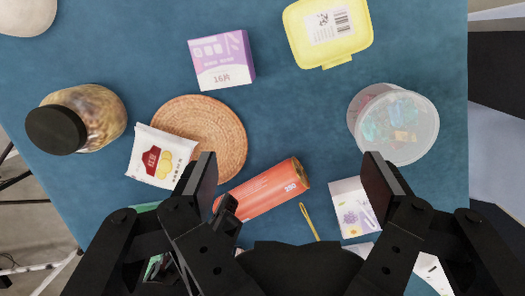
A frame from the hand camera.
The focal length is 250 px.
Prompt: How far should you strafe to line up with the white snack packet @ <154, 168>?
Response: 189 mm to the left

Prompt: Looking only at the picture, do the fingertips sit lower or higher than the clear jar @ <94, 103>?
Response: lower

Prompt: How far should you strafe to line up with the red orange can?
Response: 30 mm to the left

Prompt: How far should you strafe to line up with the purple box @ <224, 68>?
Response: 74 mm to the left

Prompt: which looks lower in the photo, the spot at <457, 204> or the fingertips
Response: the spot at <457, 204>

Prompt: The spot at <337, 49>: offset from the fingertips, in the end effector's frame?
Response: 59 mm to the right; 32 mm up; 156 mm forward

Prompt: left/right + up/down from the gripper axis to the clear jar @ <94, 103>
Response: 246 mm to the left; 42 mm down

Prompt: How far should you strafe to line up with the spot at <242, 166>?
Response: 64 mm to the left

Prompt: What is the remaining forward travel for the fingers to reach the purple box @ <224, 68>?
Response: 186 mm

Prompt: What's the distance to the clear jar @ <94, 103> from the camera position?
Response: 329 mm

